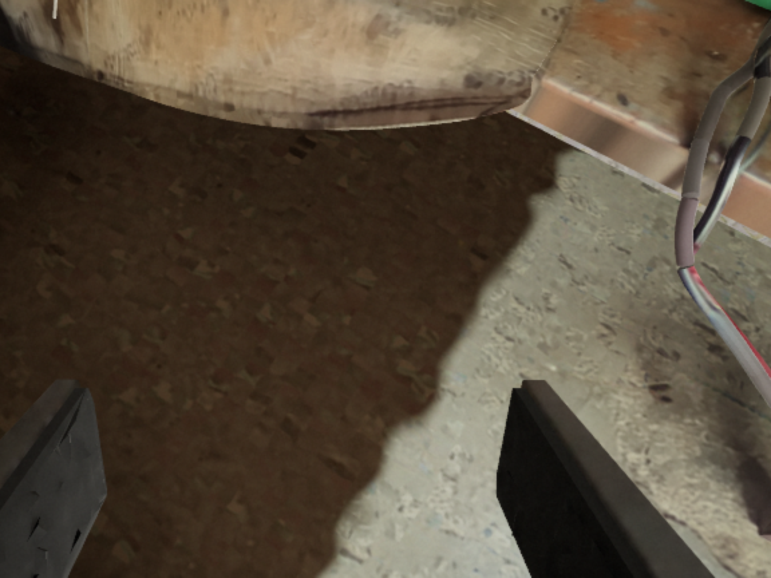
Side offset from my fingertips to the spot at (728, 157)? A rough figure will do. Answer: 22 centimeters right.
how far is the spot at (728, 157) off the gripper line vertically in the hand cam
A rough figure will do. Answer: 2 centimeters up.
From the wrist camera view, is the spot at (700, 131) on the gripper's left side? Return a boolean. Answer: False
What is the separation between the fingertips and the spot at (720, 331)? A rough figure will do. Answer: 30 centimeters.
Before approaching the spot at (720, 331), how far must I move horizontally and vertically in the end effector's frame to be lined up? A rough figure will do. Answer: 23 centimeters right, 7 centimeters down.
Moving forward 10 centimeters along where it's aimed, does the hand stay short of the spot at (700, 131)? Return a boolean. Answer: True
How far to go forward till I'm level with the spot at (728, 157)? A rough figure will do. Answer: 22 centimeters.
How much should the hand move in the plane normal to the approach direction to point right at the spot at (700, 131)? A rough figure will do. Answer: 22 centimeters right, 3 centimeters up.
